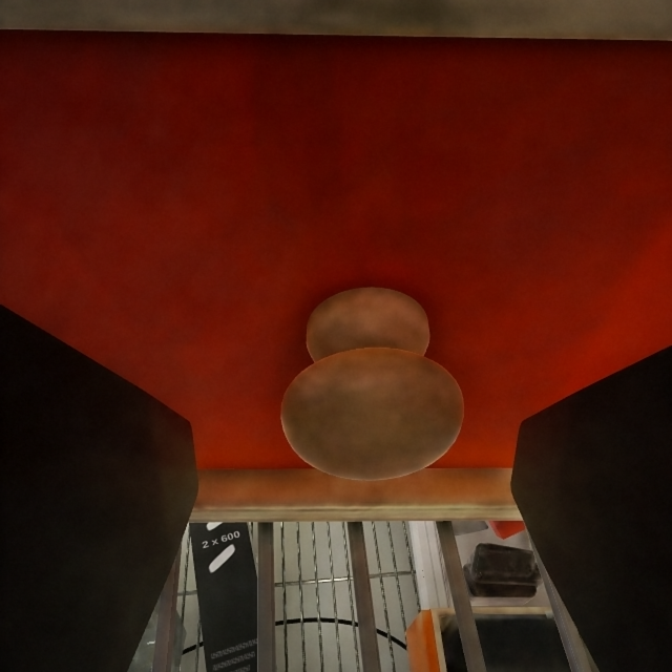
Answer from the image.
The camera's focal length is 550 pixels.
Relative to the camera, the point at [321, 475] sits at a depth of 11.7 centimeters.
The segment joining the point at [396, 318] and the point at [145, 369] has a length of 4.3 centimeters.
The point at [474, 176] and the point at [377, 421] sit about 3.0 centimeters from each other.
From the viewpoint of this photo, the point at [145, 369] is 9.0 centimeters away.
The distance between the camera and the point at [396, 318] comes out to 7.4 centimeters.
